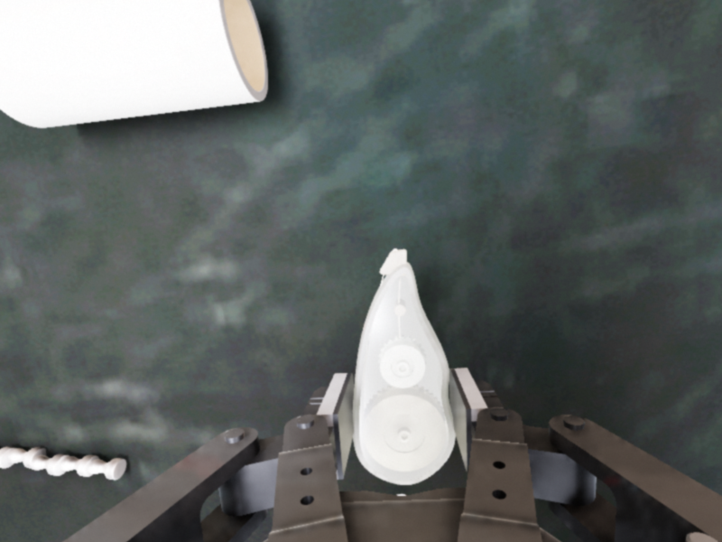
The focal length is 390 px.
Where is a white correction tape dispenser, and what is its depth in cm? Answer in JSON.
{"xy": [423, 438], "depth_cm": 14.9}
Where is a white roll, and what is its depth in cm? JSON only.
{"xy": [174, 70], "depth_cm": 14.4}
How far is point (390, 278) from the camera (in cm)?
13.8
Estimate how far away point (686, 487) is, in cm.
7.7
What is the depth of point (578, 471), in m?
0.098
